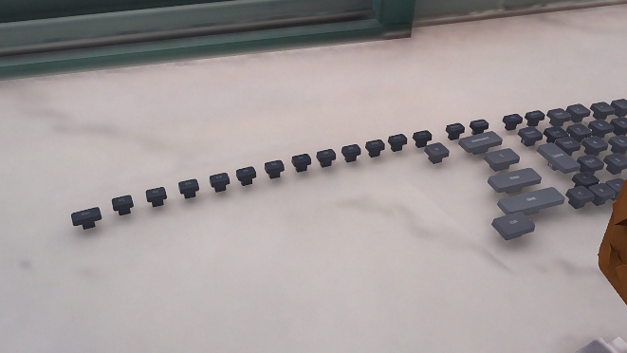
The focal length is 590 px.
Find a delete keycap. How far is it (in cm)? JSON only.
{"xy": [563, 159], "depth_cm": 47.1}
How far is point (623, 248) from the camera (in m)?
0.066
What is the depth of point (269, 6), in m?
0.658
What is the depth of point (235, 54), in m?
0.631
